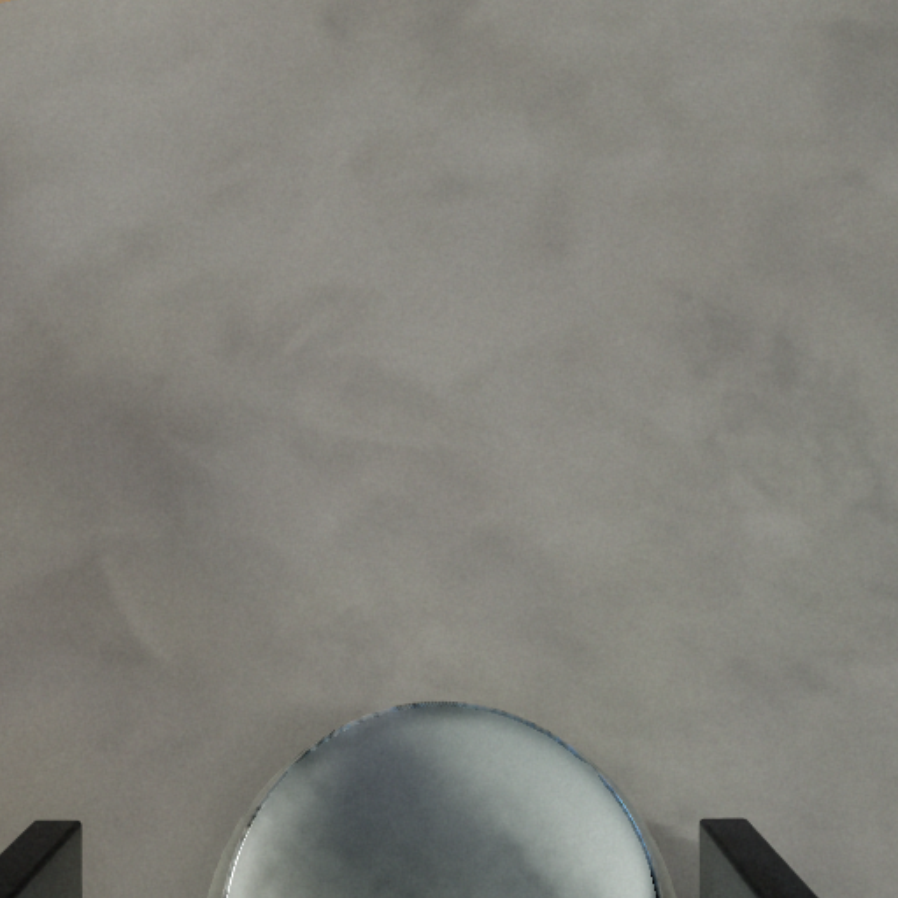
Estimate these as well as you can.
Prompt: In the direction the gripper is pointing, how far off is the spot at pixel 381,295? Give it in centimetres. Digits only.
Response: 12

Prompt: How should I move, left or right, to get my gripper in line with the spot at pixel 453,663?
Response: right

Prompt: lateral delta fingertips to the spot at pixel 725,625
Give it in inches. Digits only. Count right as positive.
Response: 3

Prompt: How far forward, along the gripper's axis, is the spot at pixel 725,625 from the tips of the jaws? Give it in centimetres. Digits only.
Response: 8

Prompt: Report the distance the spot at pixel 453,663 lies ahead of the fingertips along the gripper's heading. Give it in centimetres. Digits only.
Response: 7

